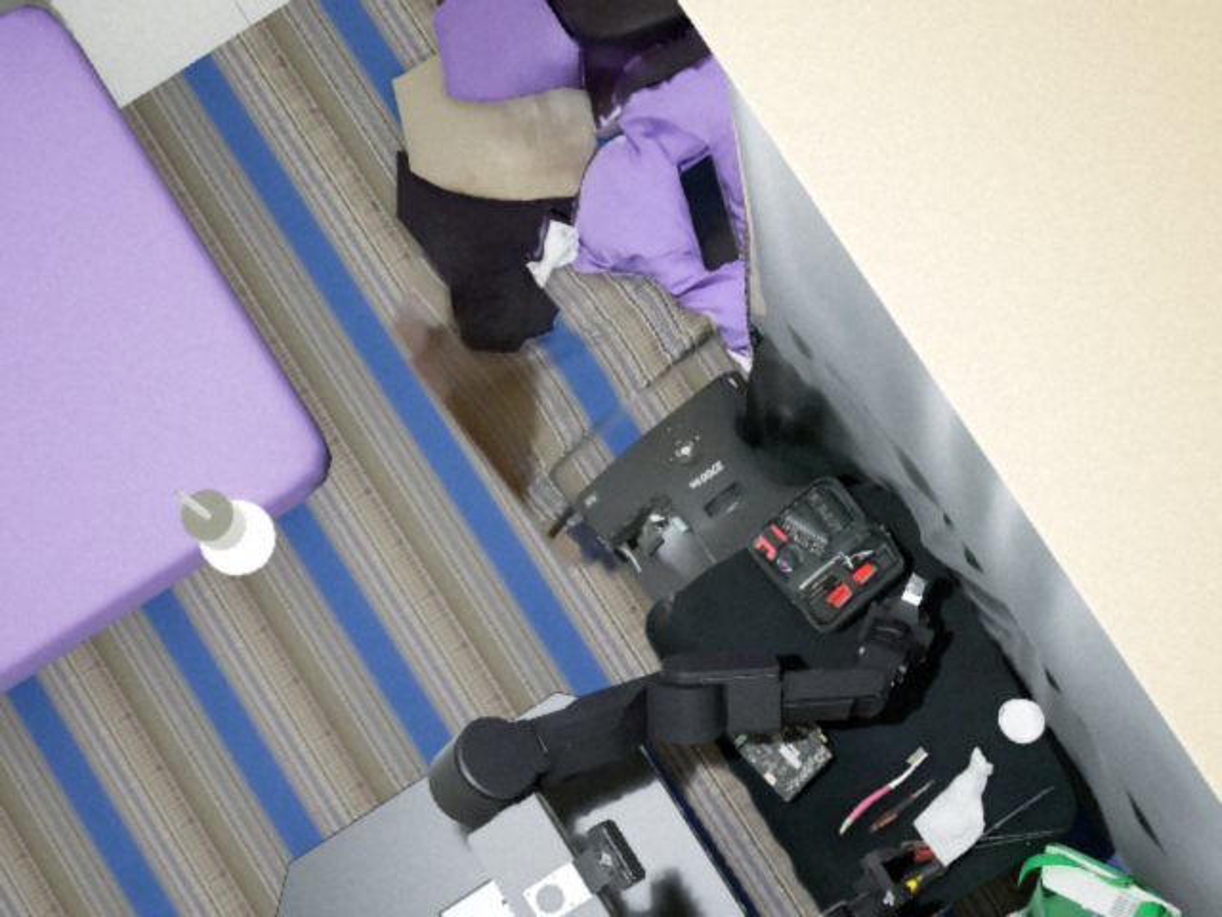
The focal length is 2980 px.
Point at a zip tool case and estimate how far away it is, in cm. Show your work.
Location: (877, 549)
Opposite edges: (786, 505), (870, 601)
Span in pixels = √((870 - 786)² + (601 - 505)²) = 128 px
Physical span ≈ 20.1 cm
Depth = focal length × physical span / span in pixels = 2980 × 20.1 / 128 = 468.0 cm
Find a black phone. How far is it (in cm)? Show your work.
Location: (720, 243)
Opposite edges: (695, 163), (725, 265)
Span in pixels = √((725 - 695)² + (265 - 163)²) = 106 px
Physical span ≈ 17.1 cm
Depth = focal length × physical span / span in pixels = 2980 × 17.1 / 106 = 480.7 cm
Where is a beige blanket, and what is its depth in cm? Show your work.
Location: (522, 155)
Opposite edges: (399, 111), (589, 158)
Span in pixels = √((589 - 399)² + (158 - 111)²) = 196 px
Physical span ≈ 32.8 cm
Depth = focal length × physical span / span in pixels = 2980 × 32.8 / 196 = 498.7 cm
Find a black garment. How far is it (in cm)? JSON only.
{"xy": [480, 228], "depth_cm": 490.2}
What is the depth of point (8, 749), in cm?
482.9
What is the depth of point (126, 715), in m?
4.82
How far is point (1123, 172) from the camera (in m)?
3.02
